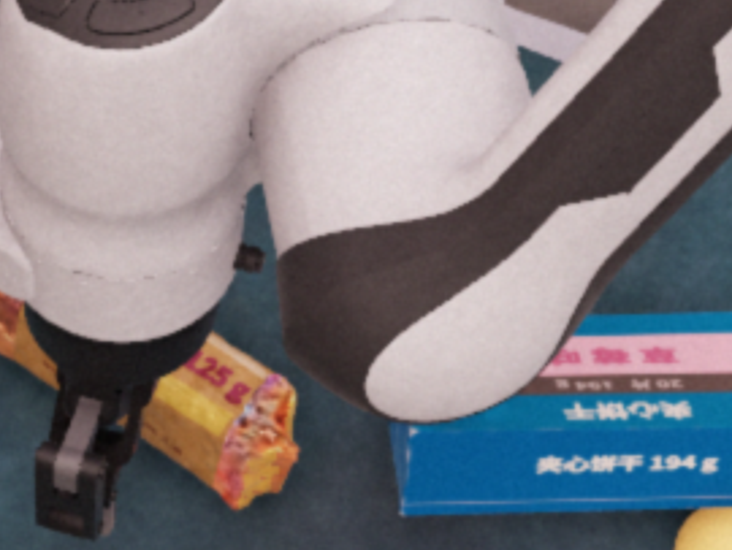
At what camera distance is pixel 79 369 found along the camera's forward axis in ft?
3.026

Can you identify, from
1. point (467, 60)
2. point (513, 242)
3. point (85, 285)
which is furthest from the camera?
point (85, 285)

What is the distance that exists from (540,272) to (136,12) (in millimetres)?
148

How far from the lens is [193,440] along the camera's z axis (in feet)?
3.653

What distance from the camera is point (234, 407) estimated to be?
1106mm

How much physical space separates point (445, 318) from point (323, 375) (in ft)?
0.173

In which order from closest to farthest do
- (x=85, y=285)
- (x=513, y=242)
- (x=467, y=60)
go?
(x=513, y=242), (x=467, y=60), (x=85, y=285)

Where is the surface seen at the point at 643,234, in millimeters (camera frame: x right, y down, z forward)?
(87, -13, 755)

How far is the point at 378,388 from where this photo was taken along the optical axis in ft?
2.535

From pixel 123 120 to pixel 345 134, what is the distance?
0.231ft

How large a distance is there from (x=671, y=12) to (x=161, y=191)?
0.198 m

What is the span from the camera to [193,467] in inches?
44.48

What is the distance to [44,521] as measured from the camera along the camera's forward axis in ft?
3.175

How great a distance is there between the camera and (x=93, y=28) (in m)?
0.747

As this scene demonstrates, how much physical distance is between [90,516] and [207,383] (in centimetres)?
16.7

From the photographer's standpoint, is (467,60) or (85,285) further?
(85,285)

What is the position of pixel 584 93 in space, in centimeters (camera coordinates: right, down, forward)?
(6.4, -5.4, 70.9)

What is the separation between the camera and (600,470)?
1094 millimetres

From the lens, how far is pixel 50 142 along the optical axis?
785mm

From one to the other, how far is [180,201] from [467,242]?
120 millimetres

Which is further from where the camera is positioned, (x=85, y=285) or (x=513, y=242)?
(x=85, y=285)

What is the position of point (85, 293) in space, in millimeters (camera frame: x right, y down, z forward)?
(-99, 7, 858)
